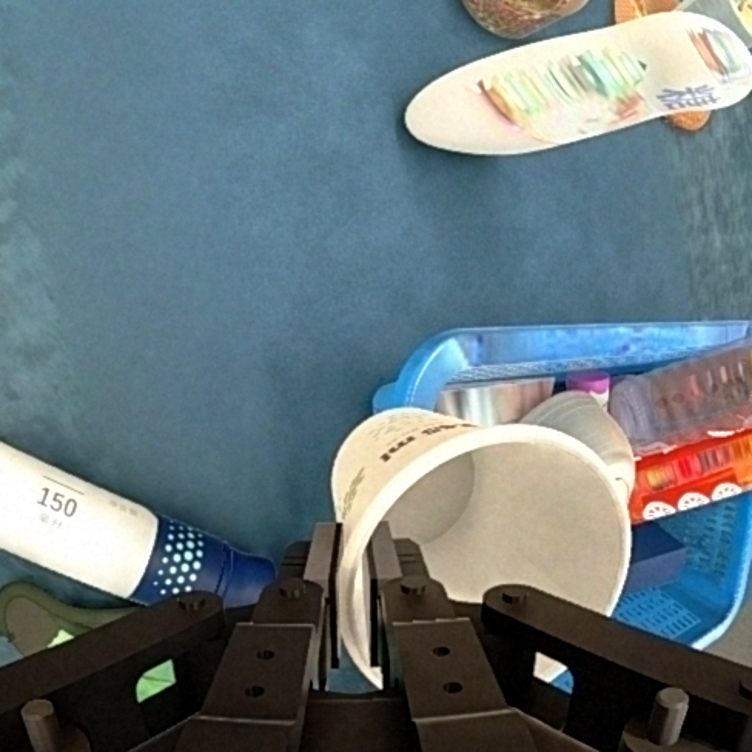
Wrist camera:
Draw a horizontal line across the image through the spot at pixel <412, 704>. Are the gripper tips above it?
yes
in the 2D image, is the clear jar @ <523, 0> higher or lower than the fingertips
higher
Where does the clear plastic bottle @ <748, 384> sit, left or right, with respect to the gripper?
right
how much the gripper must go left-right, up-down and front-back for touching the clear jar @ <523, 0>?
4.5 inches right; 10.8 inches up; 8.4 inches forward
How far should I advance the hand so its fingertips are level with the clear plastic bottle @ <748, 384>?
approximately 6.7 inches
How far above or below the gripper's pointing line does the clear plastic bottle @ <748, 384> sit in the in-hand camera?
1.0 inches up
